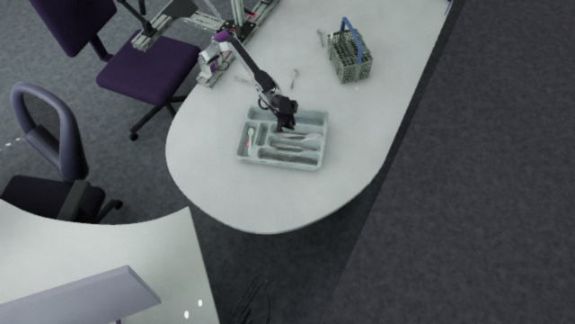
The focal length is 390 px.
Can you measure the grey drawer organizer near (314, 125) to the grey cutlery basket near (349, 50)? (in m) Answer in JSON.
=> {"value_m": 0.43}
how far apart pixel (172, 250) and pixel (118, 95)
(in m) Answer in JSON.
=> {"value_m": 1.76}
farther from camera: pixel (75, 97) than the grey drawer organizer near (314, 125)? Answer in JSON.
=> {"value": true}
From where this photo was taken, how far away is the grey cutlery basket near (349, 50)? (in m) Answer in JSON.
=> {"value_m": 1.81}
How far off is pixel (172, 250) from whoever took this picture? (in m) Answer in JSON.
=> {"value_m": 1.45}
